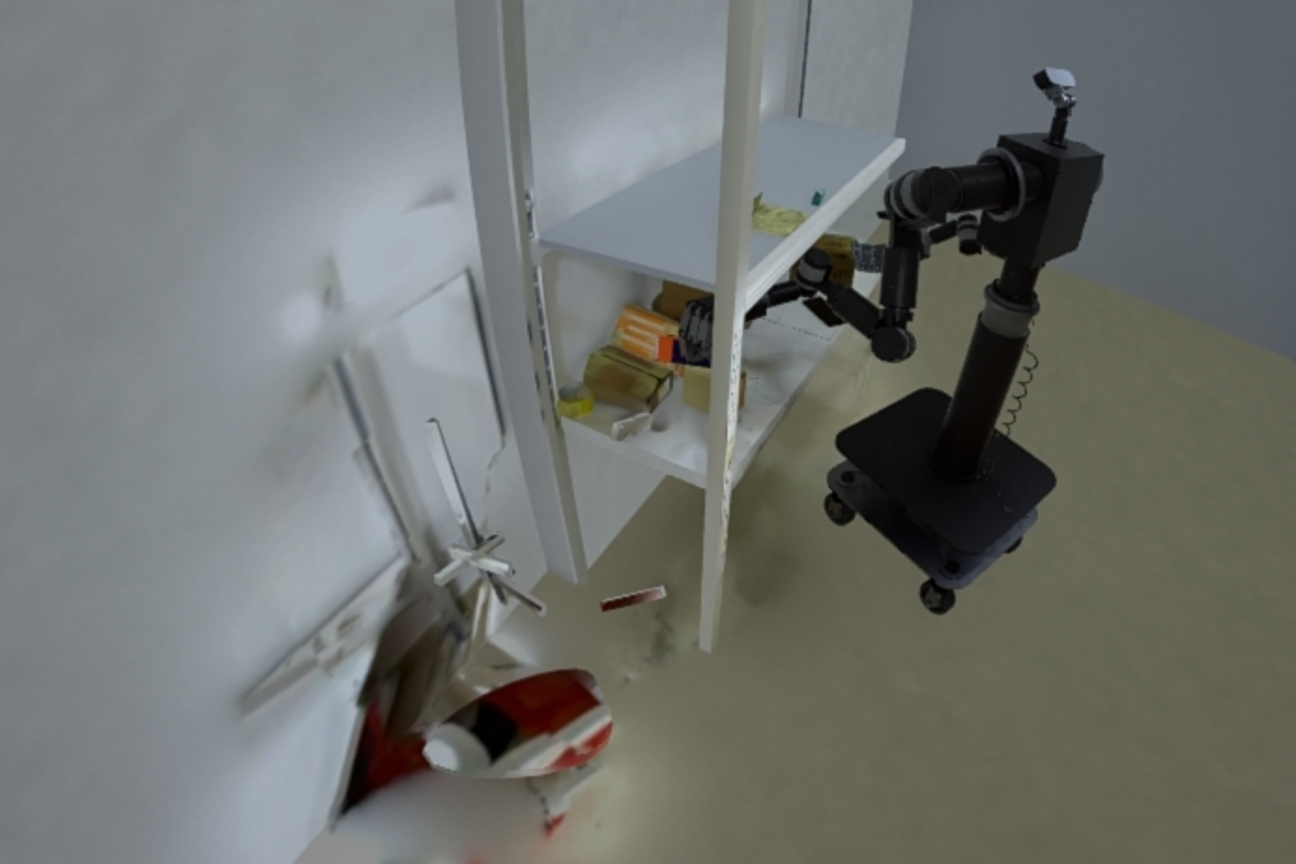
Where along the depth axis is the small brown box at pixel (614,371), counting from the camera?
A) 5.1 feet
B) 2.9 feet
A)
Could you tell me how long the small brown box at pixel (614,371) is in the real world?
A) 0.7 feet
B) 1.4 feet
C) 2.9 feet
A)
